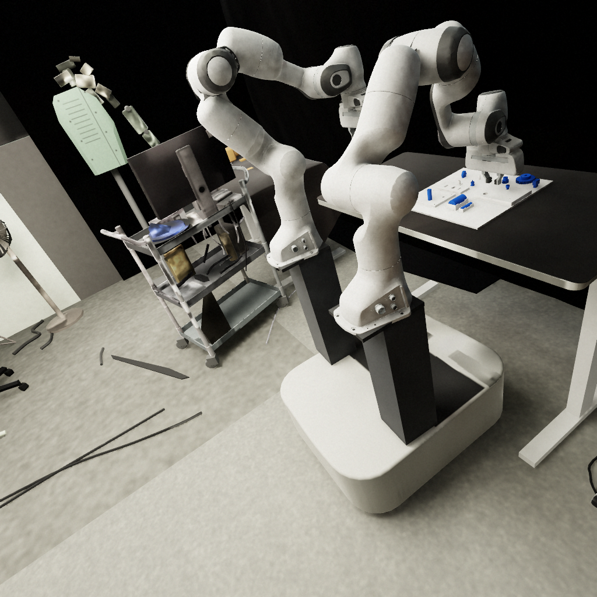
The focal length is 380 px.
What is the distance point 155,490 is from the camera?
1806 mm

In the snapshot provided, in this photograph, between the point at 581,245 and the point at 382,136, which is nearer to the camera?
the point at 382,136

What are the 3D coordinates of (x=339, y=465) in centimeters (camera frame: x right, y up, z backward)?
(14.1, -57.9, -133.2)

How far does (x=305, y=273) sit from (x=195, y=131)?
1178mm

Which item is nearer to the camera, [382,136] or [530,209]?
[382,136]

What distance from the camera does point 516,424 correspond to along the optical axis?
158.2cm

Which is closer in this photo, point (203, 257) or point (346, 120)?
point (346, 120)

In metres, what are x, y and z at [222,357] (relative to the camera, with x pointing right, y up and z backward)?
(-0.485, -0.377, -2.450)

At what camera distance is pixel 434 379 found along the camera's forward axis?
1508 mm

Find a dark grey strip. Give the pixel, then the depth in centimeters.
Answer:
[179,376], 240.7 centimeters

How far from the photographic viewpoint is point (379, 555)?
134.5 centimetres

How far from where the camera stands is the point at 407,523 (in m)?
1.399

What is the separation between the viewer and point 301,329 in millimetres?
2459

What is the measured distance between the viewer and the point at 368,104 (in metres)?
0.828

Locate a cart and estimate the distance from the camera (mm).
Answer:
[216, 331], 2401 mm

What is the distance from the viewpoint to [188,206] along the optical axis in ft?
7.855

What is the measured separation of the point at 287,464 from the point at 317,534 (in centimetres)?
32.7

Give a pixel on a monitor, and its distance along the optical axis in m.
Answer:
[192, 151], 2.074 m

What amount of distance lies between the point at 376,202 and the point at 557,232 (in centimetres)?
66.4

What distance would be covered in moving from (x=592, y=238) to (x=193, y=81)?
1.192m
